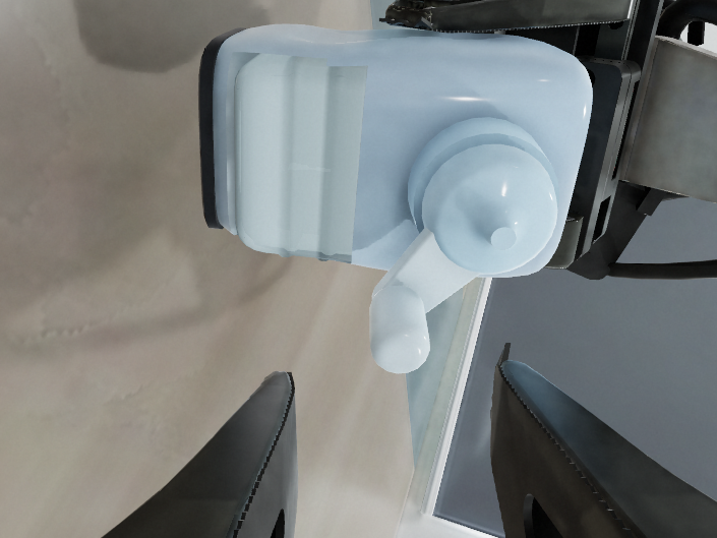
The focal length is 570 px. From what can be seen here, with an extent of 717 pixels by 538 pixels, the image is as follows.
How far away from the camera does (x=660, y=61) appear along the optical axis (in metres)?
0.186

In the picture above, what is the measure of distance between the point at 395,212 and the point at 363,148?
0.016 m

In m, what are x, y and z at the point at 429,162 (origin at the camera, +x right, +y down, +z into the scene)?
(0.014, -0.021, 0.109)

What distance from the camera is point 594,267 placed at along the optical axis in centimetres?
30.7

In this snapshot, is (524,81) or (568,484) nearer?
(568,484)

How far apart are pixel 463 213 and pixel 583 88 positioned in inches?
1.67

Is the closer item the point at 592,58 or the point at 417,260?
the point at 417,260

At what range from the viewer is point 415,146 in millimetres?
116

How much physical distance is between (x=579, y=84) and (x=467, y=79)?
0.081 ft

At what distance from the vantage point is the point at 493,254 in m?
0.107

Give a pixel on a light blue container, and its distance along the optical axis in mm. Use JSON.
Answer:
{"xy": [436, 100], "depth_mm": 113}

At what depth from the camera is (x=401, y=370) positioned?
0.340 feet

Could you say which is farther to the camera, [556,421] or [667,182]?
[667,182]

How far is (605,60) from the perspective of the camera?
0.183m

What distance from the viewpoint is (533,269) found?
13.6 cm

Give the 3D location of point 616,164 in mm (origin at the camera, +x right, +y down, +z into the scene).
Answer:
(94, -38, 203)

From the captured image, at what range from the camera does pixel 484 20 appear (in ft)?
0.443

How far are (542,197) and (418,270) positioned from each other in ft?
0.088
